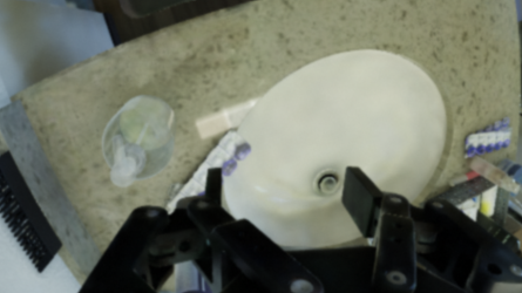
Tell me the up/down offset of the comb relative to the end effector's line of sight in the wrist image. Measure in cm. Roughly is fine.
Down: 11 centimeters
By how much should the gripper move forward to bring its tips level with the comb? Measure in cm. Roughly is fine.
16 centimeters
Next target the spot at pixel x=367, y=24: what gripper-frame move gets the fingertips there? Measure in cm. Roughly is fine.
Right: 17 centimeters; up: 11 centimeters; forward: 29 centimeters
As seen by the hand camera, should the hand move up or down to line up on the spot at pixel x=272, y=12?
Up
Distance the end effector must still advance to come level with the spot at pixel x=196, y=144? Measure in cm. Roughly is fine.
27 centimeters
